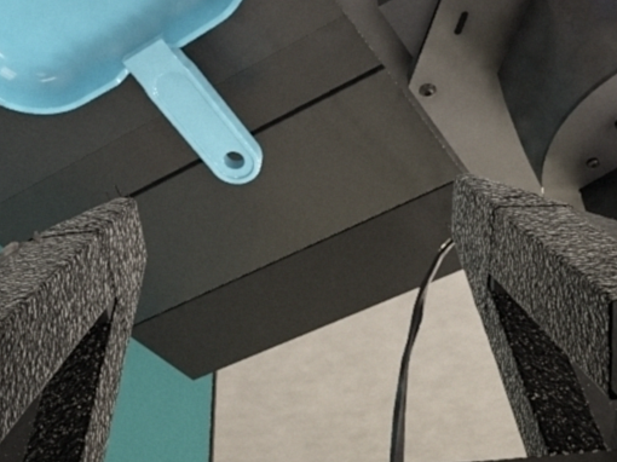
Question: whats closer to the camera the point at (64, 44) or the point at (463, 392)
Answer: the point at (64, 44)

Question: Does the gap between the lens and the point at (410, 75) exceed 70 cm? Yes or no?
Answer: no

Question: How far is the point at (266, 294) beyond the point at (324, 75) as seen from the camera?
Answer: 13.0 cm

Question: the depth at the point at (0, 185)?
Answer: 50.2 cm

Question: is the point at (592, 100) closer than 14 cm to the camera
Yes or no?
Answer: no

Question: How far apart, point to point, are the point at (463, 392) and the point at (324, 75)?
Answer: 172.0 cm

